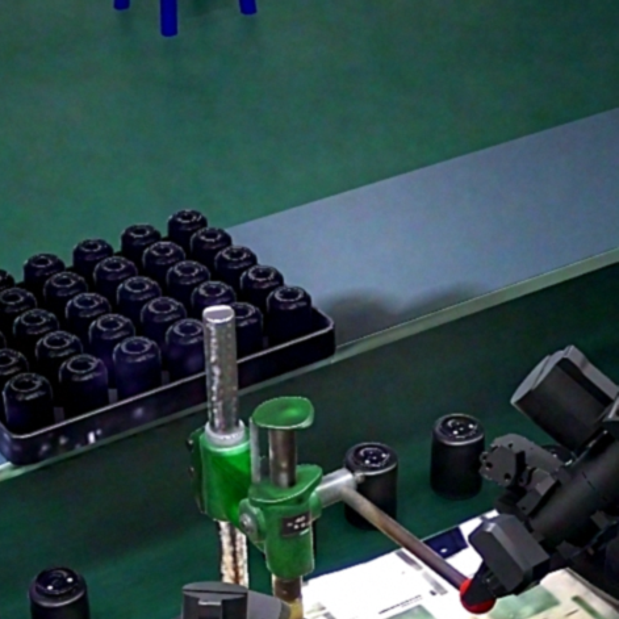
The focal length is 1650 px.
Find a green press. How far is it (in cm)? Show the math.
Position in the image: (270, 527)
Edge pixels: (205, 309), (286, 579)
Apparent size = √((286 - 205)² + (579 - 309)²) = 282 px
True size ≈ 26.2 cm
Depth = focal length × true size / apparent size = 1650 × 26.2 / 282 = 153.3 cm
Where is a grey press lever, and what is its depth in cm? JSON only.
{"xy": [337, 486], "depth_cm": 155.4}
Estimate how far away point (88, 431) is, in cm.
206.1
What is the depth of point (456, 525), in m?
1.937
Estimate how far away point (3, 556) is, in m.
1.926
